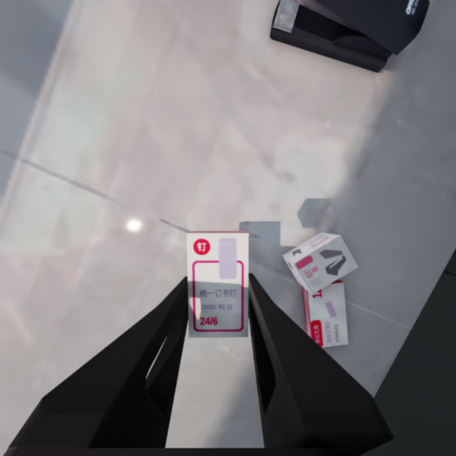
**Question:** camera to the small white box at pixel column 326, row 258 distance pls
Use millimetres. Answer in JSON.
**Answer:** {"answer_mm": 157}

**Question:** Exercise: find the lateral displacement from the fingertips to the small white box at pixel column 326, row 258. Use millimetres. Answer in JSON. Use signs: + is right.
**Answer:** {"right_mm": 97}

